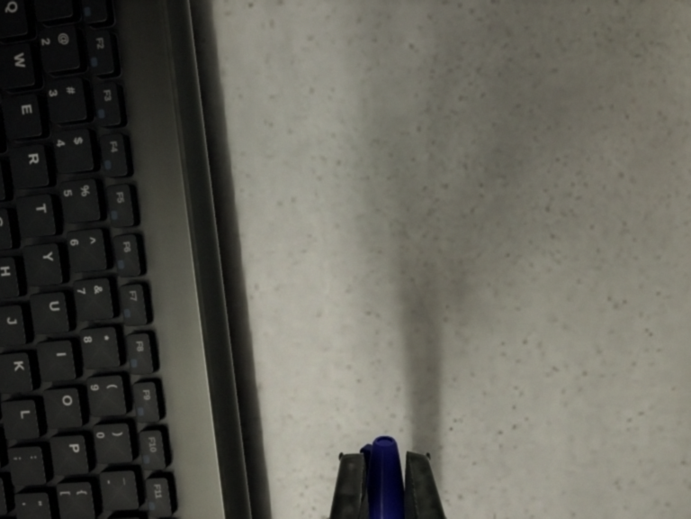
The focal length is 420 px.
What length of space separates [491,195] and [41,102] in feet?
0.588

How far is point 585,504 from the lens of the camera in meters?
0.182

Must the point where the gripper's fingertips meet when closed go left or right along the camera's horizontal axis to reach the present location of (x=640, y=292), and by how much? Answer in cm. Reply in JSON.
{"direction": "right", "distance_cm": 11.6}

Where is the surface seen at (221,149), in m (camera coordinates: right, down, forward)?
(-0.052, -0.047, 0.183)

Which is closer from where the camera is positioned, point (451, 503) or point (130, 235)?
point (130, 235)

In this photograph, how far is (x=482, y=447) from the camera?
0.600 ft

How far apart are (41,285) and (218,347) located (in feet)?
0.231

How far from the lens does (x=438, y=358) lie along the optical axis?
182 millimetres

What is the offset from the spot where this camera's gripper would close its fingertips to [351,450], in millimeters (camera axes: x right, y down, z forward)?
(-9, 14, 57)

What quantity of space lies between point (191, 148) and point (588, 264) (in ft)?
0.558

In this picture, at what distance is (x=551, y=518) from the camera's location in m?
0.183

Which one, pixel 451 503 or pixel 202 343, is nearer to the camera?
pixel 202 343

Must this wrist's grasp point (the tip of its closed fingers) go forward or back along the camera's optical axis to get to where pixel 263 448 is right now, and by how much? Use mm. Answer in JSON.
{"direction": "forward", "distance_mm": 58}

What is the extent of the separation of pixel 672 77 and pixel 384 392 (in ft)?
0.601

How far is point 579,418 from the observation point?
180mm

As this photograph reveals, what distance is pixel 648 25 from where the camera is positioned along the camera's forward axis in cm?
17.2

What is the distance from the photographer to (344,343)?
184 mm

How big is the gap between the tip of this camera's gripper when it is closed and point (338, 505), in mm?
30

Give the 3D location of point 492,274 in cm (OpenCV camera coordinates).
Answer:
(6.4, 0.6, 17.9)

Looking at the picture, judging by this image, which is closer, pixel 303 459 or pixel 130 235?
pixel 130 235

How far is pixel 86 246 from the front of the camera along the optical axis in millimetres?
166

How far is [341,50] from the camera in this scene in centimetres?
17.9

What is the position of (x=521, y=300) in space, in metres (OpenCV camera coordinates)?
(0.077, 0.018, 0.179)

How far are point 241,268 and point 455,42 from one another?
0.433 ft

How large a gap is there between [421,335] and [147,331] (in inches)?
4.31
